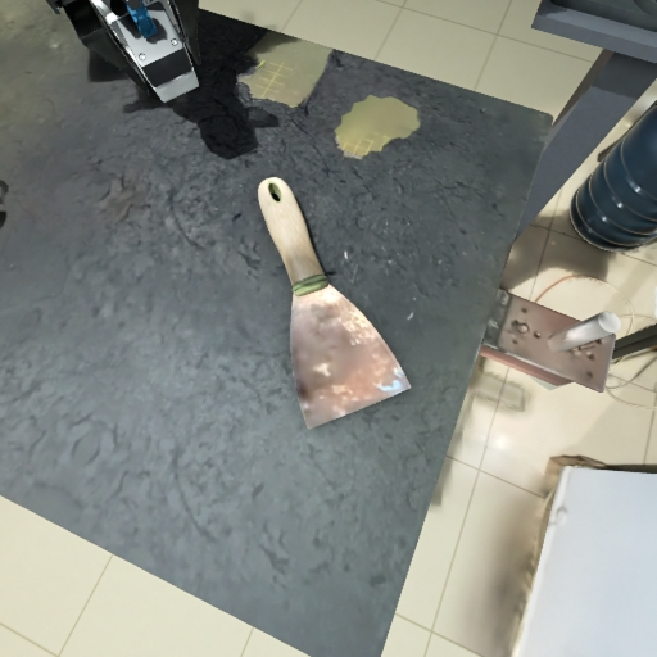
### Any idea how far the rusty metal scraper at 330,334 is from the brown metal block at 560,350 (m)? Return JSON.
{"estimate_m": 0.17}

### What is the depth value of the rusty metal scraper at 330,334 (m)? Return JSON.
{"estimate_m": 0.28}

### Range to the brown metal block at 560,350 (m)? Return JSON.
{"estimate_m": 0.29}

